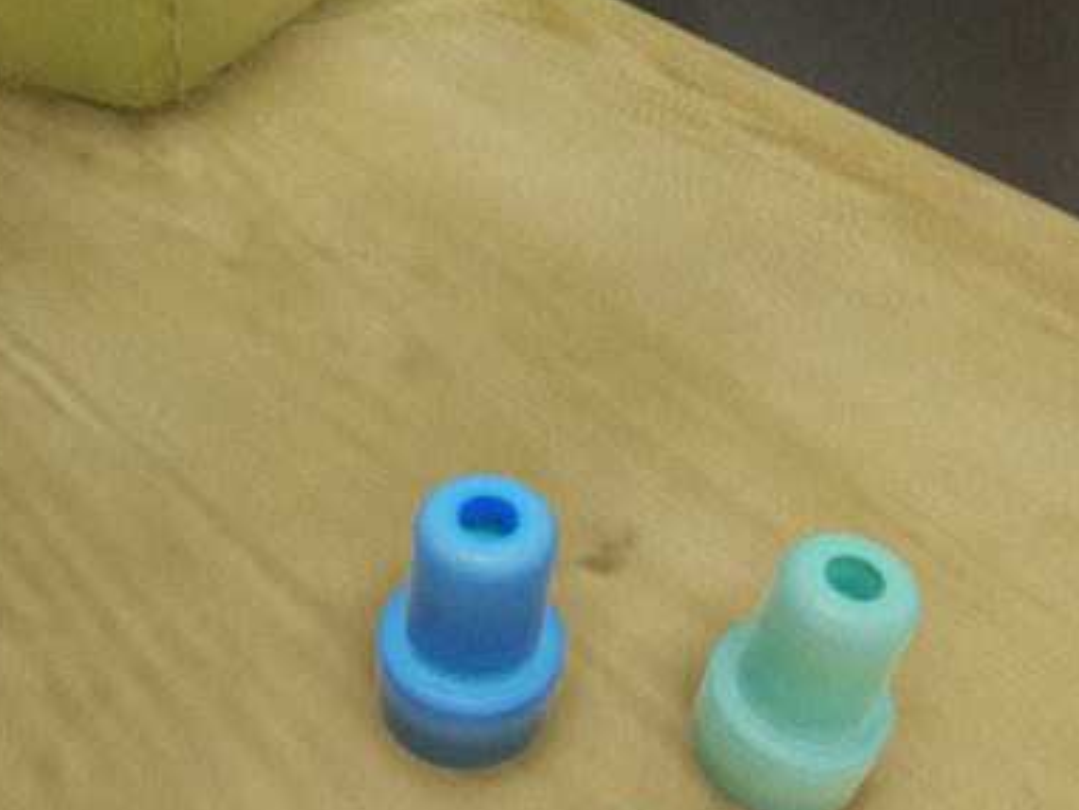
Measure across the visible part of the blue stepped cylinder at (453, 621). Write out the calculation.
Real size ≈ 2.5 cm
Edges: (380, 621), (560, 621)
Apparent size = 560 − 380 = 180 px
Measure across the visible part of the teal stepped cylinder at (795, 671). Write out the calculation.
Real size ≈ 2.5 cm
Edges: (716, 644), (891, 705)
Apparent size = √((891 − 716)² + (705 − 644)²) = 185 px
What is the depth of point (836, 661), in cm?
13.2
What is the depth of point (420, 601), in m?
0.136
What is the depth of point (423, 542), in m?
0.131
